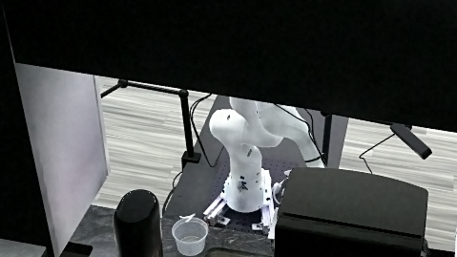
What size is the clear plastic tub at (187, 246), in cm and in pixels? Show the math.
Actual span ~ 13.1 cm
Opposite edges: (189, 216), (189, 256)
Apparent span = 256 - 216 = 40 px
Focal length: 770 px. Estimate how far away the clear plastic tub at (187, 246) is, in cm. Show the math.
Depth = focal length * actual span / apparent span = 770 * 13.1 / 40 = 252.2 cm
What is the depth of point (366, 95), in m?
1.421
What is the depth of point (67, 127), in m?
1.817
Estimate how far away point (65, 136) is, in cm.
181.4
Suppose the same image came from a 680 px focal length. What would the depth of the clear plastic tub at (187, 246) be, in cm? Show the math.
Depth = focal length * actual span / apparent span = 680 * 13.1 / 40 = 222.7 cm
